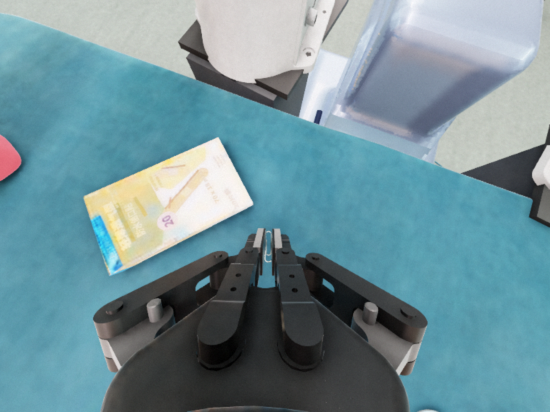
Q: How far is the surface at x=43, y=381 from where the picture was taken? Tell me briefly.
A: 17 centimetres.
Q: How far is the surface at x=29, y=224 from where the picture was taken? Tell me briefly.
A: Somewhere near 19 centimetres.
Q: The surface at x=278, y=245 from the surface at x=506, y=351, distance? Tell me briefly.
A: My estimate is 27 centimetres.
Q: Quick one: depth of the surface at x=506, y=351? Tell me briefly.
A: Somewhere near 18 centimetres.
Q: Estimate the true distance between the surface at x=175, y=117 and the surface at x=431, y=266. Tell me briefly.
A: Looks like 35 centimetres.
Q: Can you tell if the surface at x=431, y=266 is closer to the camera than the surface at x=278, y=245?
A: Nope
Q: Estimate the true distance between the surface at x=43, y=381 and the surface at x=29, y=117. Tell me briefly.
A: That's roughly 30 centimetres.
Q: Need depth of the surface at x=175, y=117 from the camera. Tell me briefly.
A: About 22 centimetres from the camera.
